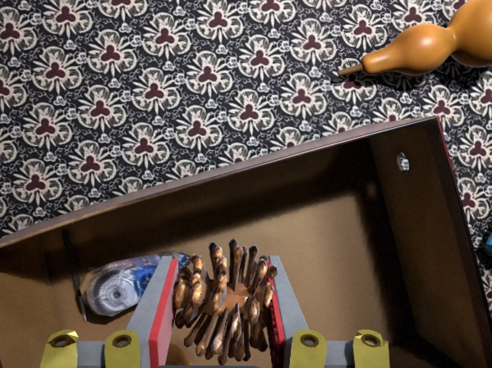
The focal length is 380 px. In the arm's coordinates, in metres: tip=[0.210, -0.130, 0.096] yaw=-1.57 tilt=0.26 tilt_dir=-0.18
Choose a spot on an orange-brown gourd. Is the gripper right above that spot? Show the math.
Orange-brown gourd: pixel (454, 39)
Going straight down, the gripper lands at: (216, 224)
Offset right in the image ~ 0.195 m
Offset up in the image ~ 0.157 m
Image right, in the arm's axes = (cos(yaw), sin(yaw)) = (cos(-1.57), sin(-1.57)) = (0.001, -1.000)
Image up, in the arm's axes = (-sin(yaw), cos(yaw)) = (1.000, 0.001)
Move = offset right * image right + offset up * image up = 0.195 * (0.001, -1.000) + 0.157 * (1.000, 0.001) = (0.157, -0.195) m
New position = tip + move = (0.210, -0.130) + (0.157, -0.195) = (0.367, -0.325) m
Distance to move = sqrt(0.157**2 + (-0.195)**2) = 0.250 m
Lined up (within 0.02 m)? 0.250 >= 0.02, so no
